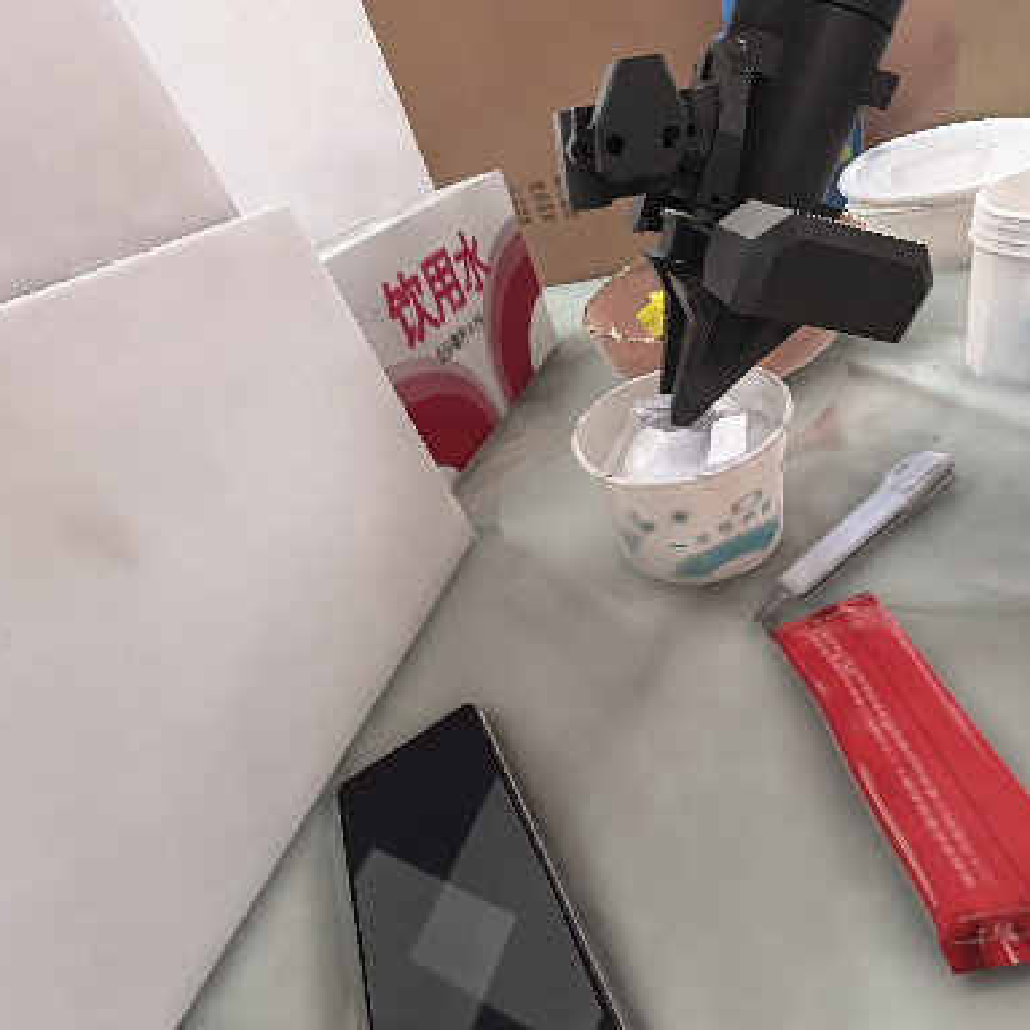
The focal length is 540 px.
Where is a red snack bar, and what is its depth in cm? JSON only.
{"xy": [1020, 865], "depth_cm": 15.5}
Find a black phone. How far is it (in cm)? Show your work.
Location: (473, 918)
Edge pixels: (357, 951), (550, 863)
Size in the image = sqrt((550 - 357)**2 + (951 - 863)**2) = 212 px
Physical size ~ 7.5 cm
Distance = focal length * physical size / size in the image = 540 * 7.5 / 212 = 19.1 cm
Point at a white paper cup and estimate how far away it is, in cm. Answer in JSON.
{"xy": [701, 513], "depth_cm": 25.3}
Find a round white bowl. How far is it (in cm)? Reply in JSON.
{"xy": [1017, 143], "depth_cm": 52.2}
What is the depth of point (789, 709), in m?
0.22
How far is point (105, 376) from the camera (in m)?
0.19
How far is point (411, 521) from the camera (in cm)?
32.7
